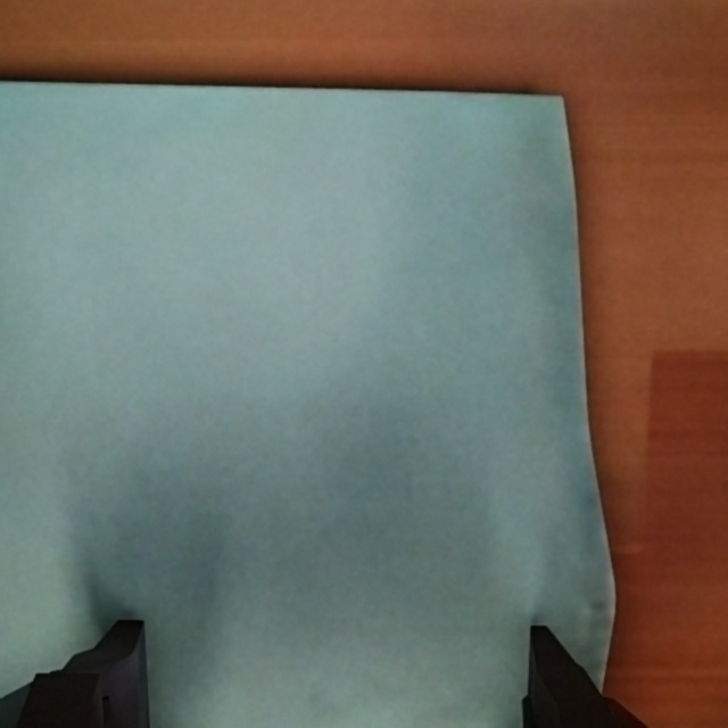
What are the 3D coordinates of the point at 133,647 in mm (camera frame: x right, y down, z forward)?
(-30, 37, 107)

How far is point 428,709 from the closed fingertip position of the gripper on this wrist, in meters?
0.01

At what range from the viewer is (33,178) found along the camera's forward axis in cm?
10.3

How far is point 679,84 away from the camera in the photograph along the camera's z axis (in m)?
0.11

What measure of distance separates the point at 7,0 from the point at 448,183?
6.1cm

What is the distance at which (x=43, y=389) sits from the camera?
108 millimetres

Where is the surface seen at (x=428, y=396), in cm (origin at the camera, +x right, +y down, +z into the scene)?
(0.8, 0.4, 10.8)

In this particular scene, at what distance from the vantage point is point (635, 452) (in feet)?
0.38

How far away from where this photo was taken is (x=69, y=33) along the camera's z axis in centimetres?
10.5

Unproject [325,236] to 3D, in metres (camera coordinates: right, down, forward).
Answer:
(-0.005, -0.016, 0.104)

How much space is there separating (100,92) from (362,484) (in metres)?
0.06

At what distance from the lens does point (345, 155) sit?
10.2 cm

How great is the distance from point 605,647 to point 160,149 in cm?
9.0

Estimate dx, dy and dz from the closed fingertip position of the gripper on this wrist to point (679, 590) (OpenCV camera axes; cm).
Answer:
(5.1, -1.3, 0.3)

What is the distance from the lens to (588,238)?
0.11 meters

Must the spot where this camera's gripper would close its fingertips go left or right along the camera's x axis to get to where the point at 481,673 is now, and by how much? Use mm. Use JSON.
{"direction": "right", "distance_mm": 21}

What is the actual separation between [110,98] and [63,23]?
14mm

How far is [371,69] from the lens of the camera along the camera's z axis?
0.348ft

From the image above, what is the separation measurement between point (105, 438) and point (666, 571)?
0.08 metres

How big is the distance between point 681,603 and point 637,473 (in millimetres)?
21

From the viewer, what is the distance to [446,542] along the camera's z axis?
0.367 feet
